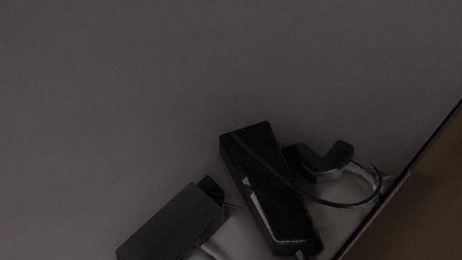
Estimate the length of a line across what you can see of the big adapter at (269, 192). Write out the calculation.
True size ~ 6.6 cm
Opposite edges: (247, 205), (287, 184)
Apparent size = sqrt((287 - 247)**2 + (205 - 184)**2) = 45 px
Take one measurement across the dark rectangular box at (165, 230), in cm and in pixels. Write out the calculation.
True size ~ 7.3 cm
Opposite edges: (151, 216), (189, 254)
Apparent size = sqrt((189 - 151)**2 + (254 - 216)**2) = 54 px
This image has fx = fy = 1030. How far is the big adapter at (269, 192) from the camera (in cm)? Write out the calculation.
Distance = focal length * true size / apparent size = 1030 * 6.6 / 45 = 151.1 cm
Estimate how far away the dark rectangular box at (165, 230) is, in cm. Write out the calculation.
Distance = focal length * true size / apparent size = 1030 * 7.3 / 54 = 139.2 cm
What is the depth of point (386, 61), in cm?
158.8
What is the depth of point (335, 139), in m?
1.511
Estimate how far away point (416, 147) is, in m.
1.495
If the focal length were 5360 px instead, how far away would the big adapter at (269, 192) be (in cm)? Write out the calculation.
Distance = focal length * true size / apparent size = 5360 * 6.6 / 45 = 786.1 cm
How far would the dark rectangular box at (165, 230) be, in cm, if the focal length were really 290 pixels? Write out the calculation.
Distance = focal length * true size / apparent size = 290 * 7.3 / 54 = 39.2 cm
